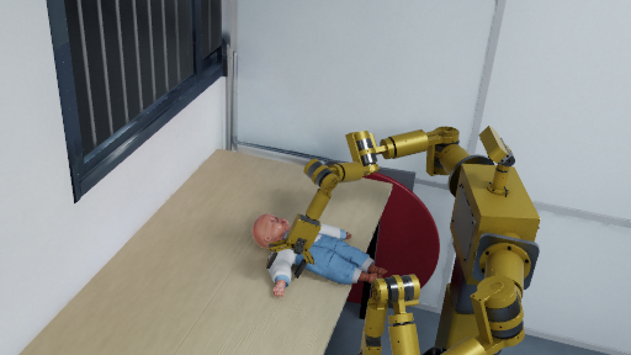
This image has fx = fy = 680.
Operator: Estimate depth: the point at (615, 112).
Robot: about 2.65 metres
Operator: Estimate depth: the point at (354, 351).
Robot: about 3.09 metres
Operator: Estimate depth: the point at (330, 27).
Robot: about 2.82 metres
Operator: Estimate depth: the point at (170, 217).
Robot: about 2.62 metres
